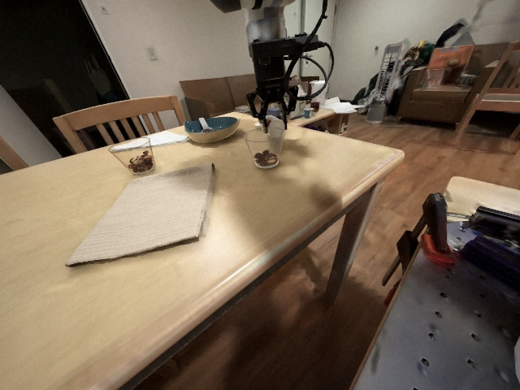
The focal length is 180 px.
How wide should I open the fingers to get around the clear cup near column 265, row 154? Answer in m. 0.069 m
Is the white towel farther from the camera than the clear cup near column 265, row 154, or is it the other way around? The clear cup
